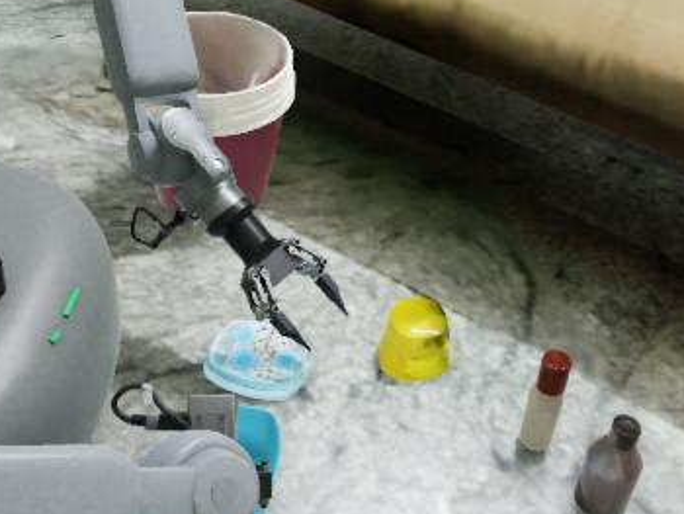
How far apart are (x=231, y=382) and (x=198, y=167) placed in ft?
0.966

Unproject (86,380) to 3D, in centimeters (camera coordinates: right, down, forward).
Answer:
(-27.5, 13.2, 110.2)

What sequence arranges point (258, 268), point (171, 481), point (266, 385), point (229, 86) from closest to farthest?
1. point (171, 481)
2. point (258, 268)
3. point (266, 385)
4. point (229, 86)

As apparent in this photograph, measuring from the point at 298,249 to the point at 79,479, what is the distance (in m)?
0.607

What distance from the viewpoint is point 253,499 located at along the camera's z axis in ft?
2.511

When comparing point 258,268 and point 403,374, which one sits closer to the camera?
point 258,268

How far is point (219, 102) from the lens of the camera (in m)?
1.386

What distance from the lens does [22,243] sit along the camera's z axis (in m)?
1.116

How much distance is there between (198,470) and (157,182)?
56.0cm

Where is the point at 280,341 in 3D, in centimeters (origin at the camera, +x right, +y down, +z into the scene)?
(-8.2, 11.3, 135.4)

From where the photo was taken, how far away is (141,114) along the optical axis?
1.208 meters

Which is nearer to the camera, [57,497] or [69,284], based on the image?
[57,497]

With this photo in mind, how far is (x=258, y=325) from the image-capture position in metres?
1.374

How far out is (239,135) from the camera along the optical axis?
1.438 metres

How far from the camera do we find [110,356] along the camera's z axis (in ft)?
3.872

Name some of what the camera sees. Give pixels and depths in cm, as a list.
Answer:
- dark bottle (610, 470): 113.7 cm
- yellow container (423, 339): 131.1 cm
- red capped bottle (544, 415): 122.0 cm

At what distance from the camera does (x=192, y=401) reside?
864 mm

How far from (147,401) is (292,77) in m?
0.765
